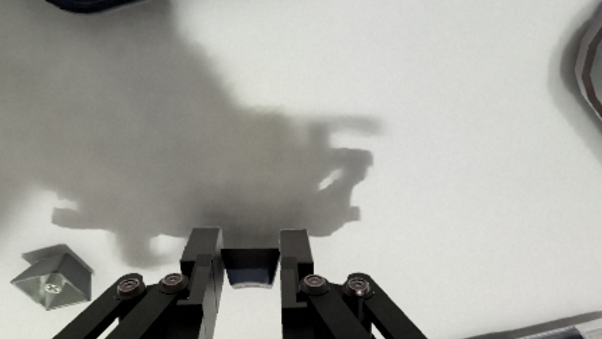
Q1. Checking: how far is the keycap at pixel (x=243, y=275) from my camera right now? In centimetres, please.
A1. About 12.1cm from the camera.

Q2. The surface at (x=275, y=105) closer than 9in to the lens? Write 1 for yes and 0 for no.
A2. 1

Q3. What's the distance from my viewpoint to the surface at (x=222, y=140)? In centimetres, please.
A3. Its depth is about 10.9cm.

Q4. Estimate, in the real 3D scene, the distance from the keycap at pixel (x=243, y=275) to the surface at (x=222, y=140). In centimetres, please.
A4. Straight line: 4.0cm.

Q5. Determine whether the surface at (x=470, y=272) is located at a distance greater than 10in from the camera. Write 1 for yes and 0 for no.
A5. 0

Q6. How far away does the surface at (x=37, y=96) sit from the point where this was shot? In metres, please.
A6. Maybe 0.097m.

